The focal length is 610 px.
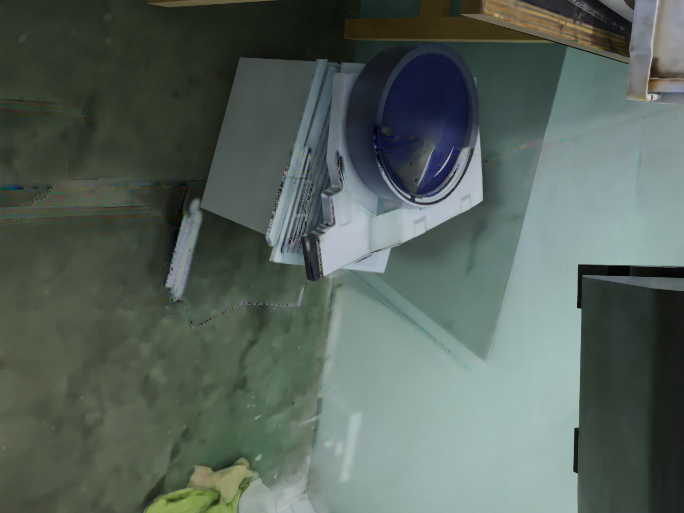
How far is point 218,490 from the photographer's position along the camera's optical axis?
143.7 cm

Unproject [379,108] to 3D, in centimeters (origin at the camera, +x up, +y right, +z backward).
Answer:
(21.2, 5.4, -87.6)

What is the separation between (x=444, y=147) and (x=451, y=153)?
29 mm

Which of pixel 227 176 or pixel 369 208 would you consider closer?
pixel 369 208

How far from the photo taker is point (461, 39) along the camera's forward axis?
3.721ft

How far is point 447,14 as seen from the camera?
1.184m

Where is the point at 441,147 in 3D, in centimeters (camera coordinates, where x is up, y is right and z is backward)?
(18.1, 16.5, -101.3)

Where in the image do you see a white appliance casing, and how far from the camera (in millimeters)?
(352, 185), 978 millimeters

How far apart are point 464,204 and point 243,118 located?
17.70 inches

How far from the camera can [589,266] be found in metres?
0.070

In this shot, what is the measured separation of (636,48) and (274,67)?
68.5cm

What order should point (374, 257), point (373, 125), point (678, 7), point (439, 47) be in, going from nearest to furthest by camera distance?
point (678, 7) < point (373, 125) < point (439, 47) < point (374, 257)

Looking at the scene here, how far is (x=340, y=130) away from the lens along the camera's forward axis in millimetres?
934

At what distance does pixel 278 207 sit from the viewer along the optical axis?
973 mm

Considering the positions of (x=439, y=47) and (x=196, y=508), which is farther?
(x=196, y=508)

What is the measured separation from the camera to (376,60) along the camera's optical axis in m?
0.921

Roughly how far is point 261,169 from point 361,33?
0.437m

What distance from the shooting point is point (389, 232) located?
3.321 ft
